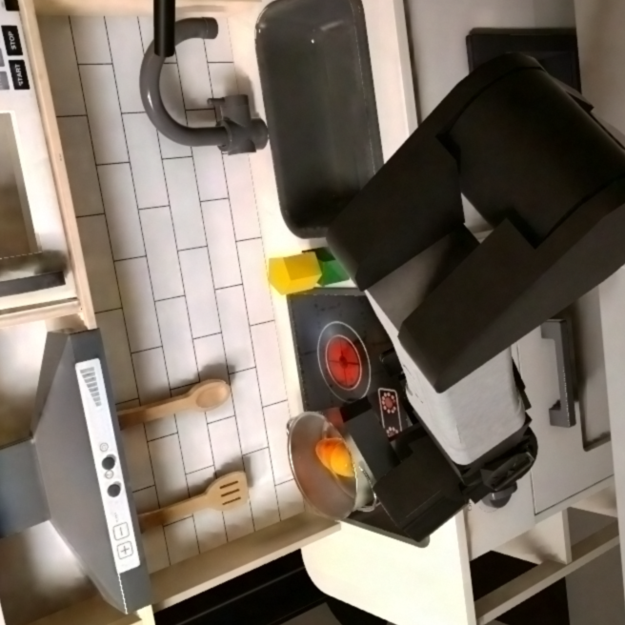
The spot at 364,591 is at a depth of 1.022 meters.
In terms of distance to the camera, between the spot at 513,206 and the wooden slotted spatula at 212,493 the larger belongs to the wooden slotted spatula at 212,493.
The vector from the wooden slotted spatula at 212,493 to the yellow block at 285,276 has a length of 0.272 meters.
